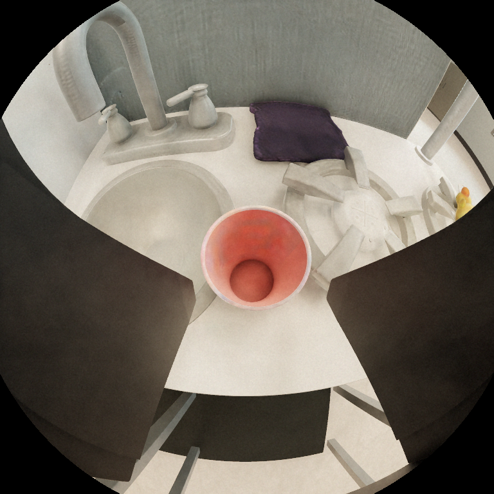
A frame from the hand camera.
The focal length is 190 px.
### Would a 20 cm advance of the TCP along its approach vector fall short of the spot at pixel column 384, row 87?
nope

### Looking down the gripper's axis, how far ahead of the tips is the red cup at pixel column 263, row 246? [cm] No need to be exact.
3 cm

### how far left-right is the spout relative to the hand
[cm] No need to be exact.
left: 9 cm

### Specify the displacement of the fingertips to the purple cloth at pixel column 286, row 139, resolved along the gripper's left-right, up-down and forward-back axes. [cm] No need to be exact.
right: 3 cm, up: 8 cm, forward: 13 cm

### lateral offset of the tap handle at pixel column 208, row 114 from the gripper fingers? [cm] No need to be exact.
left: 4 cm

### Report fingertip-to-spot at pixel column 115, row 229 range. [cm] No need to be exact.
18 cm

